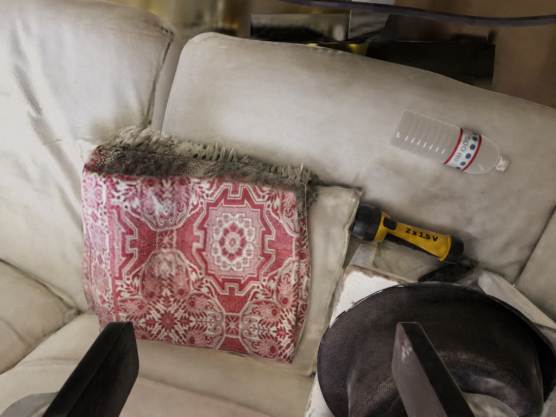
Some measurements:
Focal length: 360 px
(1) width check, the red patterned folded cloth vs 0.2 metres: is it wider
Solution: yes
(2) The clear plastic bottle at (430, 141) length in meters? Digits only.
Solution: 0.178
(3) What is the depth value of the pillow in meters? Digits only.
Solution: 0.659
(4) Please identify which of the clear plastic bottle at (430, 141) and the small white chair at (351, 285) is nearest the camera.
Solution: small white chair
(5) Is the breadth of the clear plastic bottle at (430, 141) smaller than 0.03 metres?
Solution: no
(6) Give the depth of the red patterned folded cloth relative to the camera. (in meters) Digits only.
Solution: 0.636
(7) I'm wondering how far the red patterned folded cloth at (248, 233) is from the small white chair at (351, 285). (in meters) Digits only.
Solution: 0.227
